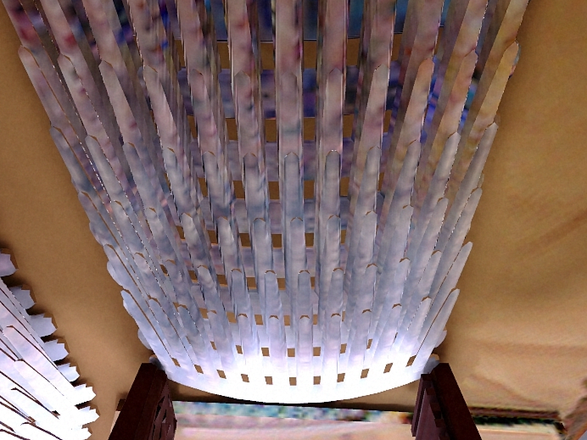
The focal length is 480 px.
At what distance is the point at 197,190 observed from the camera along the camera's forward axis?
0.236 ft

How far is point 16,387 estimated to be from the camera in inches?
4.21

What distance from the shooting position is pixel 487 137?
0.062m

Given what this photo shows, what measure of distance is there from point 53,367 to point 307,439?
69 mm

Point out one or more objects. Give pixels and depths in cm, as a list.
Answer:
- translucent hair comb [332,347]: 8.8 cm

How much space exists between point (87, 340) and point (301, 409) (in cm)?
5.7

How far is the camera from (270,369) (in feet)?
0.333

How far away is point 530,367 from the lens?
4.66 inches

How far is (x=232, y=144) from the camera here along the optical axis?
0.067m

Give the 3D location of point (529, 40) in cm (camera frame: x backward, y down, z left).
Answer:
(-6.5, -2.5, -3.3)

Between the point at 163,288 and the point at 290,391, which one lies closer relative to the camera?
the point at 163,288

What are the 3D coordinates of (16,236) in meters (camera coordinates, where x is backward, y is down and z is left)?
(-0.091, 0.003, 0.052)

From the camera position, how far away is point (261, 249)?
7.0cm

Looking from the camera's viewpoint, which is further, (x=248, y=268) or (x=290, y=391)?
(x=290, y=391)

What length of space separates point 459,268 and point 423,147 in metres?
0.023

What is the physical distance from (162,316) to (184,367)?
2.4 cm

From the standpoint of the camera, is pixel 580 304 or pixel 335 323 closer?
pixel 335 323

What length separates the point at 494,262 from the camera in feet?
0.310
